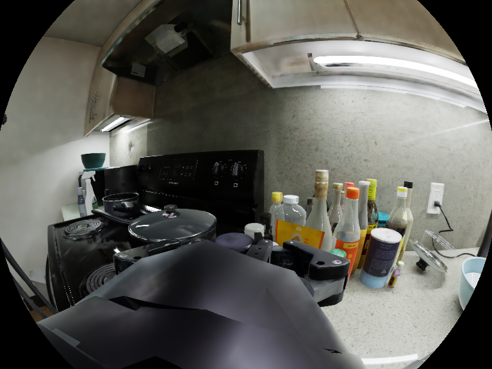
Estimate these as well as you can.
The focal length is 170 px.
Suppose you drive the end effector forward by 40 cm. Would you still come up short of the covered pan at 184,227? (yes/no)
=> No
what sideways move puts the gripper in line with the covered pan at 184,227, in cm?
=> Left 14.0 cm
